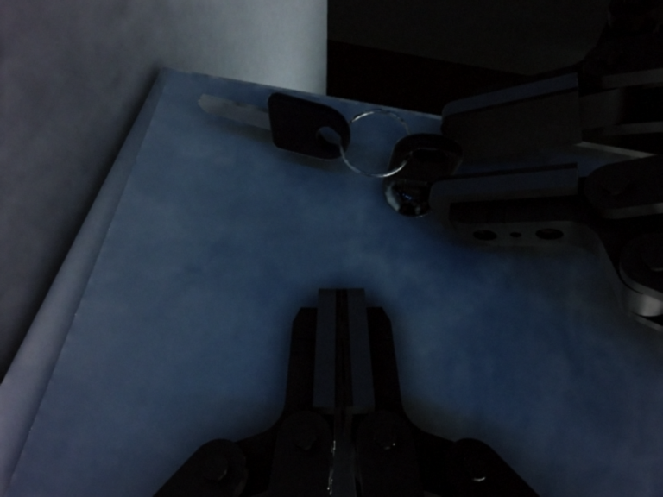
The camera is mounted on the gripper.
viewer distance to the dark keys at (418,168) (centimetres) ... 12.9
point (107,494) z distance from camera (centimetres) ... 12.6
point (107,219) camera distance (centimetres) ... 16.9
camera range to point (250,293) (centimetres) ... 14.1
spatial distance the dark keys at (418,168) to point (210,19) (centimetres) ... 18.4
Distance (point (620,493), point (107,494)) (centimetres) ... 15.3
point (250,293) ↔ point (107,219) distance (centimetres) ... 7.5
